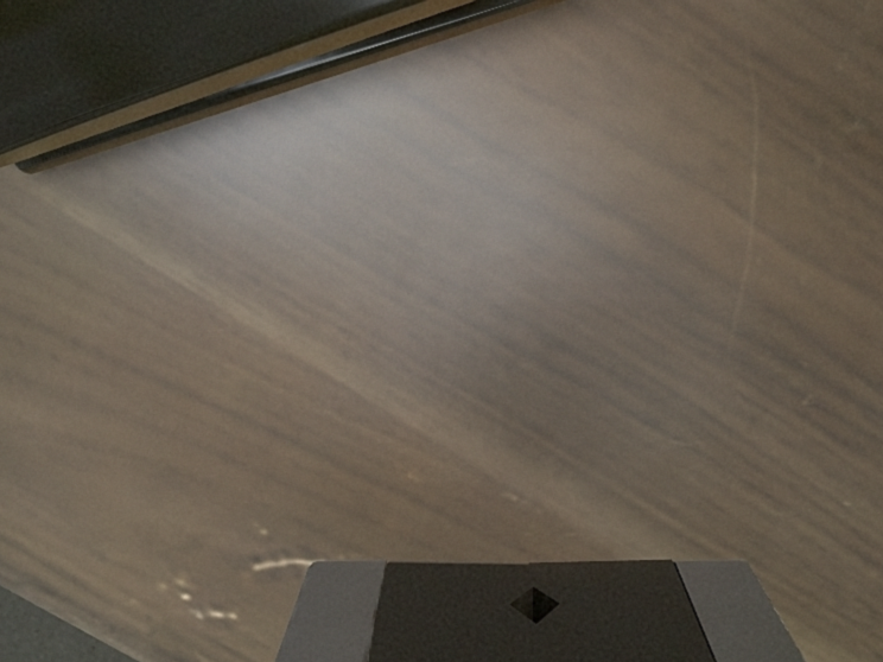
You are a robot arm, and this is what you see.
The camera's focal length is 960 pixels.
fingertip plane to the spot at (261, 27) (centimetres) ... 13.7
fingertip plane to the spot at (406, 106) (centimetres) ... 19.1
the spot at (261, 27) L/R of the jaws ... left
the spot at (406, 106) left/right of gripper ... left
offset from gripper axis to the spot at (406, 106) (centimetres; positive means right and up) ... -2.2, 3.3
